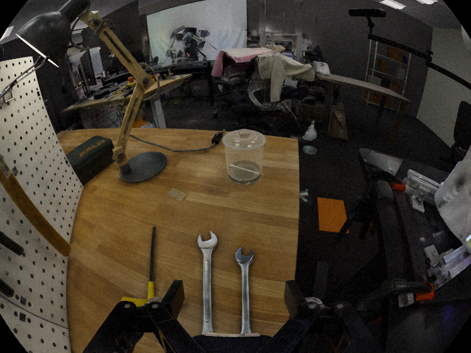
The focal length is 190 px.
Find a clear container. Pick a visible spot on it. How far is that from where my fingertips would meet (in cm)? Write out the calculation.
Where the fingertips would meet: pixel (234, 284), depth: about 15.0 cm
Clear container: pixel (239, 165), depth: about 39.3 cm
Ahead = object depth - fingertip depth = 39.3 - 15.0 = 24.3 cm
Right of the fingertips: about 1.0 cm
Down from the fingertips: about -11.9 cm
Distance = sqrt(ahead^2 + right^2 + down^2) = sqrt(24.3^2 + 1.0^2 + (-11.9)^2) = 27.1 cm
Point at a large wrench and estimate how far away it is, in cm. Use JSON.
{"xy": [206, 290], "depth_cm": 24.1}
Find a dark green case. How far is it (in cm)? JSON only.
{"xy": [83, 159], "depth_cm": 42.7}
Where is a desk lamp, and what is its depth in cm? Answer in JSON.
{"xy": [150, 164], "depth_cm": 49.5}
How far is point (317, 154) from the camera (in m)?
1.876
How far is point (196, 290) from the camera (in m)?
0.246
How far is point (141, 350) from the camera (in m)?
0.159
